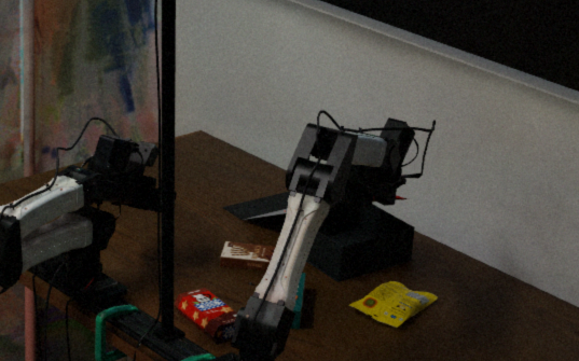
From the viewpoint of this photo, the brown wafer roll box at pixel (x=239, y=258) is 2.96 m away.
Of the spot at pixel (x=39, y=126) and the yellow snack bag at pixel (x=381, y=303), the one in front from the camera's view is the yellow snack bag at pixel (x=381, y=303).
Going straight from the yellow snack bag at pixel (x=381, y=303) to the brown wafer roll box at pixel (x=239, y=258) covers 0.32 m.
